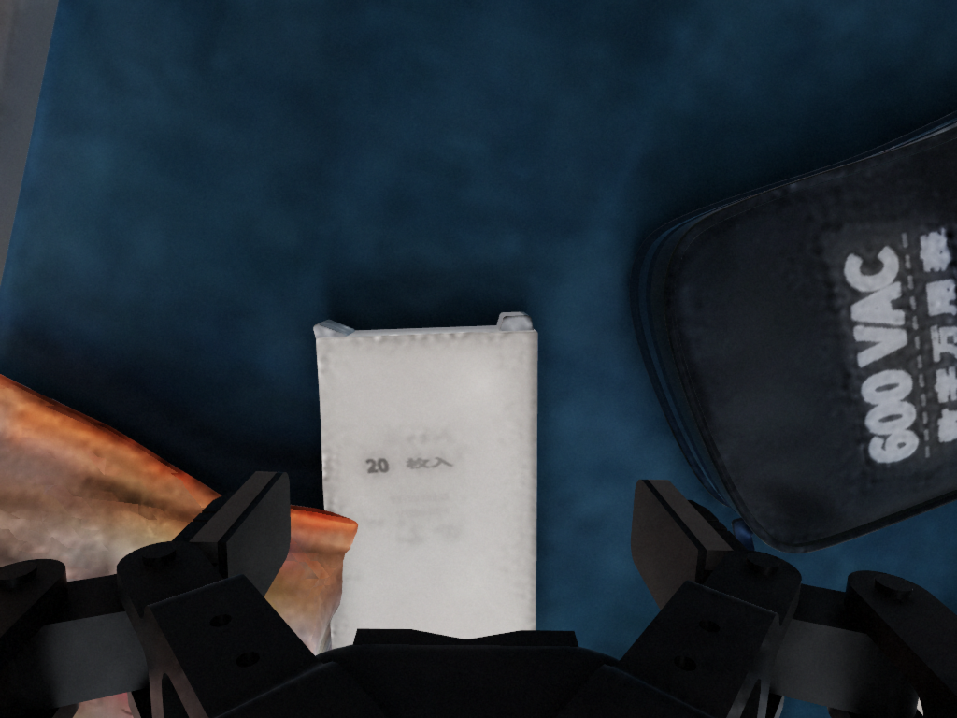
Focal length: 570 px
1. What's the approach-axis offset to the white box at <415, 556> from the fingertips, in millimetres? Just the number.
52
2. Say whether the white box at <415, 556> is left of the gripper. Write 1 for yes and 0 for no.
1
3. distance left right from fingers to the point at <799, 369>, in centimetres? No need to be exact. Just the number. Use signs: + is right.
11
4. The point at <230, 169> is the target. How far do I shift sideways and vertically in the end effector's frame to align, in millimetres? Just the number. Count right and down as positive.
[-83, -93]
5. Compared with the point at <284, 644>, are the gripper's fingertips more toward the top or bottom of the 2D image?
top
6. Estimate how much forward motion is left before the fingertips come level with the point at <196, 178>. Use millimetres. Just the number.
77
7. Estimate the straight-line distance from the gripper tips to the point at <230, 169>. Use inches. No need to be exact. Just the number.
6
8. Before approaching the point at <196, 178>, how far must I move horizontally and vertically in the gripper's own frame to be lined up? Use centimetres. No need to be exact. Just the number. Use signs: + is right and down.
[-9, -9]
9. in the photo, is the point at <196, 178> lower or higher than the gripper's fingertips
higher
